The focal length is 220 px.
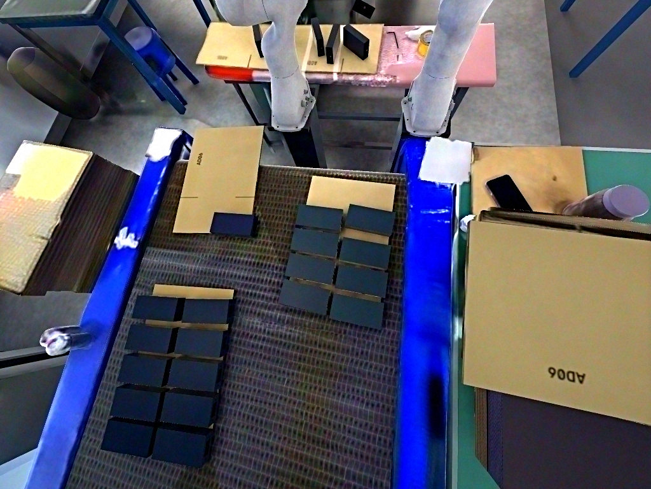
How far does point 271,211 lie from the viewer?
0.806 metres

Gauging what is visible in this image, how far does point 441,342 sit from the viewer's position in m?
0.627

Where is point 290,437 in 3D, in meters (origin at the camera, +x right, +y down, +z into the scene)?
(-0.100, 0.558, 0.625)

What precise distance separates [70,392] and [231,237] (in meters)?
0.711

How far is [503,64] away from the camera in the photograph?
180.8cm

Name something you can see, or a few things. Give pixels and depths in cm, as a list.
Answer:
- blue stool (157, 58): 177.4 cm
- dark blue-grey box (323, 220): 72.9 cm

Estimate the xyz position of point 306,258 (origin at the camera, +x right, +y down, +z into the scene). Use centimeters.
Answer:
(-6.3, 4.7, 70.4)

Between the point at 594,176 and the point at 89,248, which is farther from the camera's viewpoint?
the point at 89,248

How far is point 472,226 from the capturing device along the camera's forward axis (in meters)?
0.441

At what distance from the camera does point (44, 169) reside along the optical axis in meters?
0.747

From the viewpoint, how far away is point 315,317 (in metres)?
0.697

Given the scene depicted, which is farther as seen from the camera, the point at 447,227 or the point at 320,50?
the point at 320,50

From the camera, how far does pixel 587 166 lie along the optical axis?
2.286 ft

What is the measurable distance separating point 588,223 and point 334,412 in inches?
29.77

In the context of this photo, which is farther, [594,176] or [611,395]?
[594,176]

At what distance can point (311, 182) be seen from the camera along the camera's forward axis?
80.8 cm

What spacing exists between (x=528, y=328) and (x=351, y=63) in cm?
130.1

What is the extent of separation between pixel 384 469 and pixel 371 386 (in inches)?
7.86
